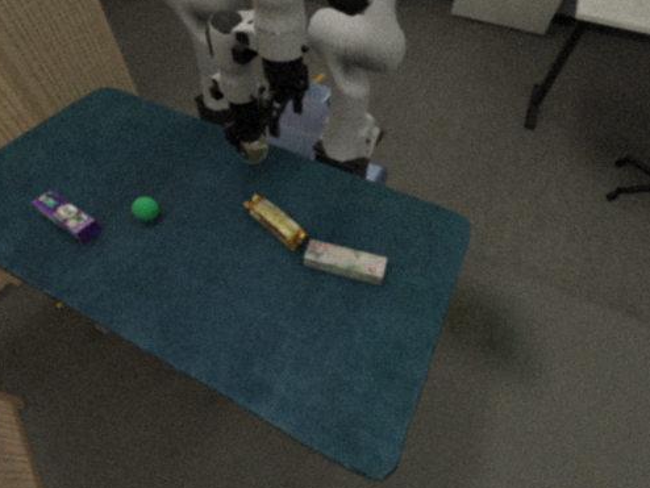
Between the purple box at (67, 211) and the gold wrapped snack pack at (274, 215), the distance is 21 inches.
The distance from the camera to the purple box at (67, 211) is 35 inches.
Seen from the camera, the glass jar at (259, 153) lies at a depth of 40 inches.
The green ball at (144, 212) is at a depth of 36 inches.
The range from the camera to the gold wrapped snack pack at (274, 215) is 37 inches.
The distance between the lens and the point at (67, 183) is 40 inches.
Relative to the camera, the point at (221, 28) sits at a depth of 29 inches.
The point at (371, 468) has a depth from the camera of 25 inches.
